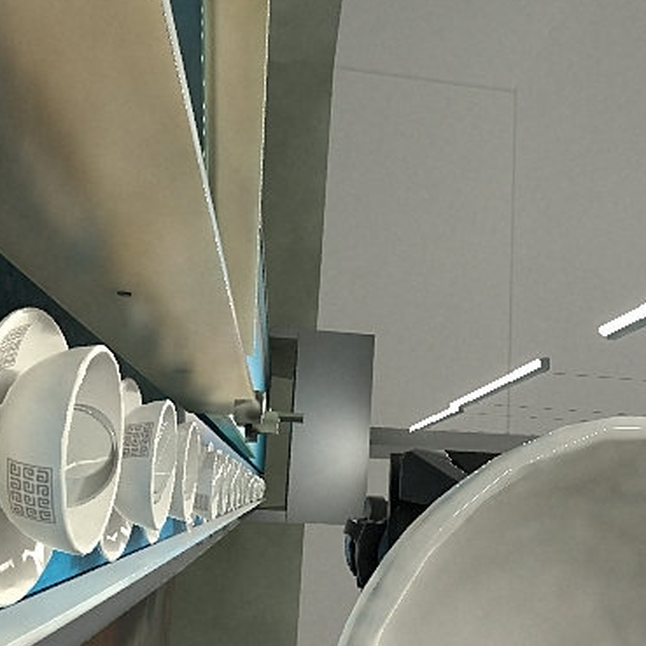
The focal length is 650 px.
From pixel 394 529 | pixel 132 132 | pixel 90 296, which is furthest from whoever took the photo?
pixel 90 296

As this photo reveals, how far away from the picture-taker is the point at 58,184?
11.30 inches

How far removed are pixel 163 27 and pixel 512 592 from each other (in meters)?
0.171

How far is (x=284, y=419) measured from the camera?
3.072 feet

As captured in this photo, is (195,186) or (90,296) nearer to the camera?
(195,186)

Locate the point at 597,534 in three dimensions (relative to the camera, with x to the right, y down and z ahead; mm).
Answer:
(60, 46, 133)

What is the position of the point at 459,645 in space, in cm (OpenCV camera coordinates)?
(2.9, 6.7, 12.7)

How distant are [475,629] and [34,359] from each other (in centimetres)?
32.9

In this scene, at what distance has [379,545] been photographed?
1.081 ft

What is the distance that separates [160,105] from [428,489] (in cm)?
16.0

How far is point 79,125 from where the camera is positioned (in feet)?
0.796

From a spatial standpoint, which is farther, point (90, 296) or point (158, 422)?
point (158, 422)

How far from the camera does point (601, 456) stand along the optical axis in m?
0.110

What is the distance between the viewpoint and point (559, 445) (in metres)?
0.099

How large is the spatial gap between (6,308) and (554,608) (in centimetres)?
33.8

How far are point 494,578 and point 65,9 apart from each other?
17.9 centimetres

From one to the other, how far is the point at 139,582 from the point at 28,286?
39.8 centimetres

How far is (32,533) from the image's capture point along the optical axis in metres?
0.324

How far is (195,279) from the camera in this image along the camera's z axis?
40.0cm

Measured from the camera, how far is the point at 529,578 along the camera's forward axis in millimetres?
133

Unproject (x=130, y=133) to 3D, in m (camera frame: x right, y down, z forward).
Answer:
(-0.067, -0.065, 0.247)

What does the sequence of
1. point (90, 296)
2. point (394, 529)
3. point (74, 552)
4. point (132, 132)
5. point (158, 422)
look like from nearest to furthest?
point (132, 132), point (394, 529), point (74, 552), point (90, 296), point (158, 422)
